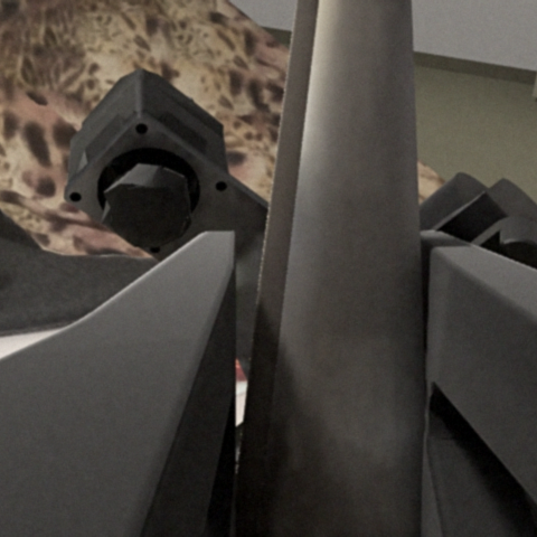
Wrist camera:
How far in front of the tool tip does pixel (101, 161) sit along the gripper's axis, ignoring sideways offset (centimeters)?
10.2 cm
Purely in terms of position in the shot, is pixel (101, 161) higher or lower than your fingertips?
higher
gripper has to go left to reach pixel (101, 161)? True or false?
true
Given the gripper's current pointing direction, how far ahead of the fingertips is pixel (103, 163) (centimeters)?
10.2 cm
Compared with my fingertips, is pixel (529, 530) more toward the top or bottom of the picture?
bottom
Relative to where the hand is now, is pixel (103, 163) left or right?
left
